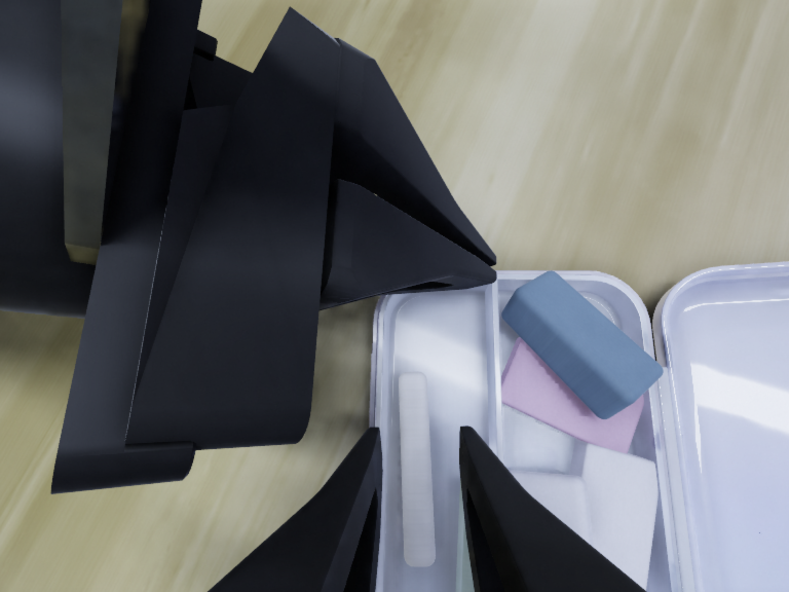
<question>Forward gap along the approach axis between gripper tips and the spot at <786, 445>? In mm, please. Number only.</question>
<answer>15</answer>
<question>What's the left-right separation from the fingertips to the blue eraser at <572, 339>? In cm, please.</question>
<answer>4.4 to the right</answer>
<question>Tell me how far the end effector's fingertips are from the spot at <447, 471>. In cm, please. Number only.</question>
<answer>3.3</answer>
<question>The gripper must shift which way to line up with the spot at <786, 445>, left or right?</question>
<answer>right</answer>
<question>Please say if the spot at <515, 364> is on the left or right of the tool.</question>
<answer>right</answer>
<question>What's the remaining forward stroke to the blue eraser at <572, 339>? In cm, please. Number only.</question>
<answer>1.9</answer>
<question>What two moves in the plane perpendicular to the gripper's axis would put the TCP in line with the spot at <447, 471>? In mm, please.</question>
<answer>10 to the right / 27 down</answer>
